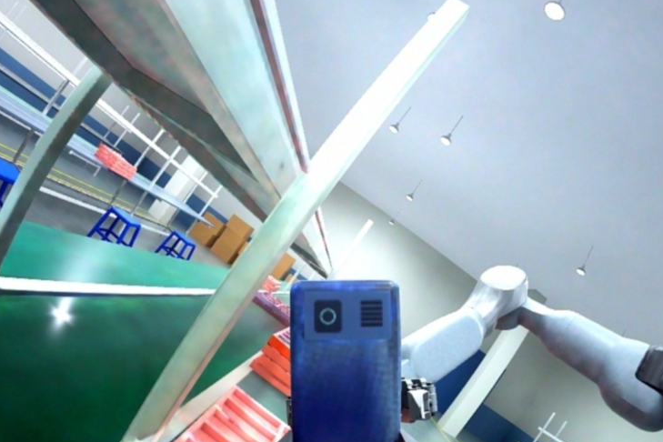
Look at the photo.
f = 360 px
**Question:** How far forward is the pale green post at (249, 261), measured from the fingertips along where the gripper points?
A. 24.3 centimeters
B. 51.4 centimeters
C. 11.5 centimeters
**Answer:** A

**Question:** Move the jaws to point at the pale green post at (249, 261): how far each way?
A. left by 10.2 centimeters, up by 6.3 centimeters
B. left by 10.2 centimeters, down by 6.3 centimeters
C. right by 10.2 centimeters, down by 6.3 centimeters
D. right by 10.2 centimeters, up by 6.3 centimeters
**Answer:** A

